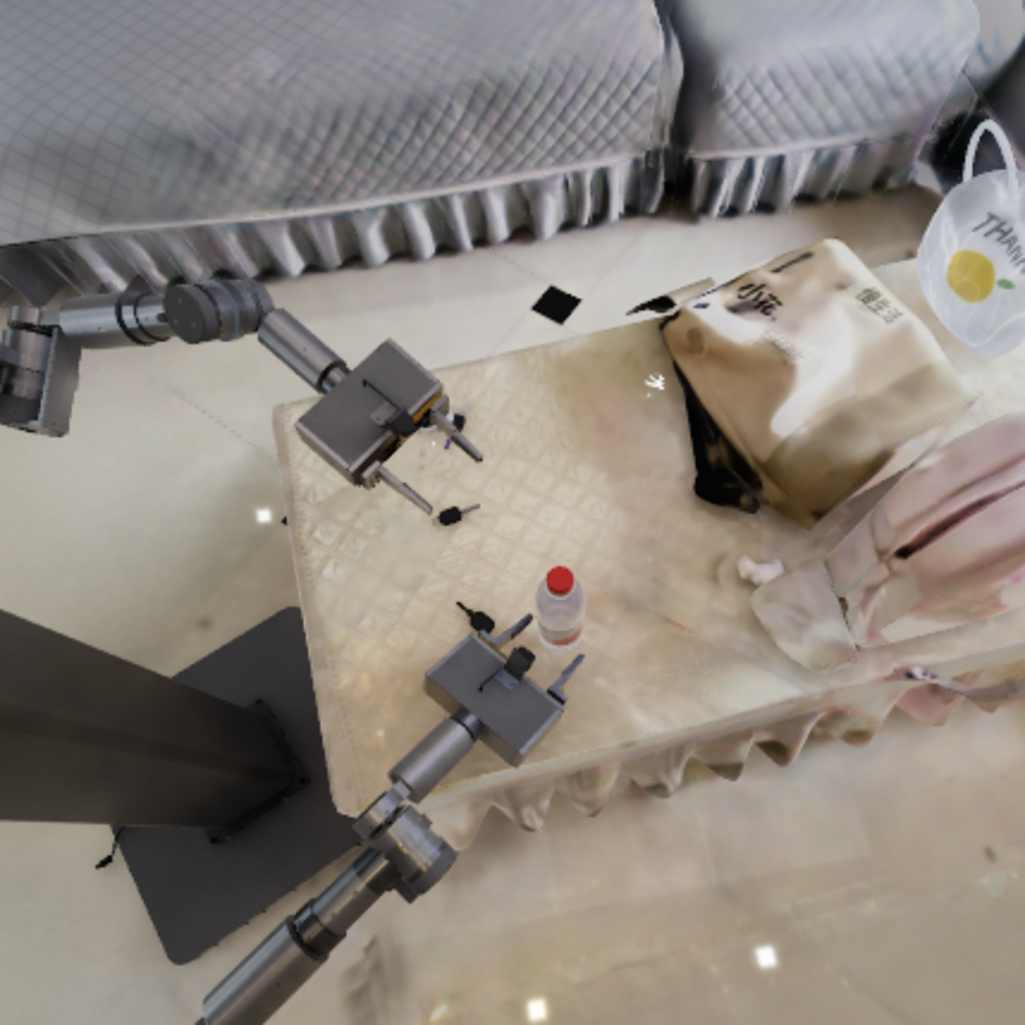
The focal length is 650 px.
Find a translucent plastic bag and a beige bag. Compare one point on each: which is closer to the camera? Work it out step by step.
Translucent plastic bag: at (983, 264), depth ≈ 97.6 cm
Beige bag: at (873, 400), depth ≈ 87.0 cm
Depths: 87.0 < 97.6
Answer: beige bag
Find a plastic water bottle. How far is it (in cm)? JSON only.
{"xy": [567, 615], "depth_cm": 74.9}
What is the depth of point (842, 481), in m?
0.879
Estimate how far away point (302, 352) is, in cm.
72.6
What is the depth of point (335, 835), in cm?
117.9
